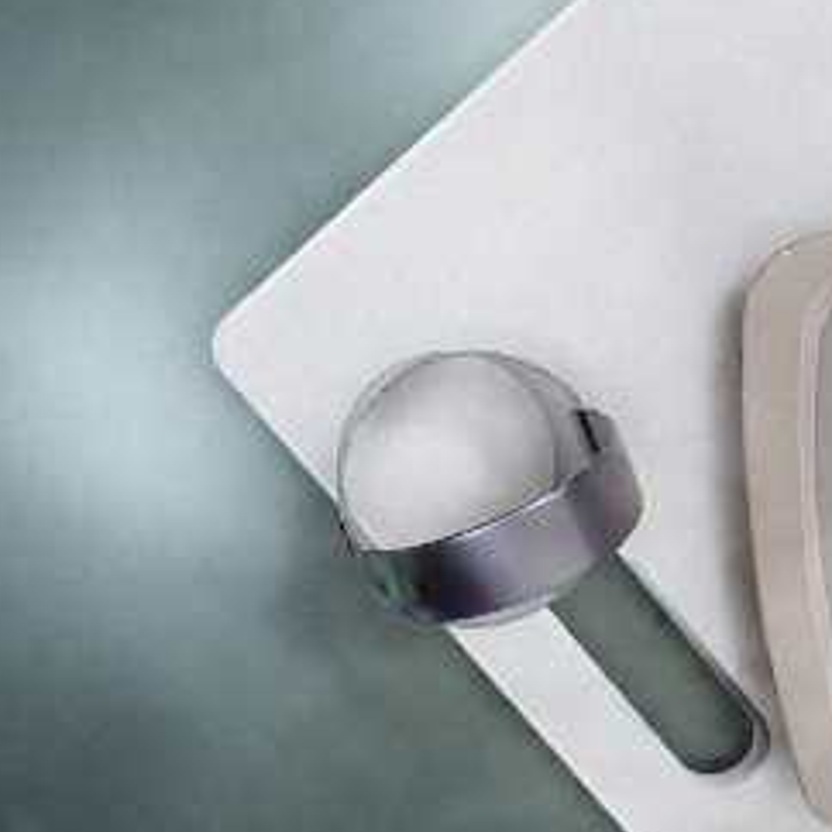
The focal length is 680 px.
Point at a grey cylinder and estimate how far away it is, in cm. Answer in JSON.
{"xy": [593, 448], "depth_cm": 13.5}
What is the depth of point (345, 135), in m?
0.159
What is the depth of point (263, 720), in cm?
18.8
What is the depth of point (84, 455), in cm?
17.4
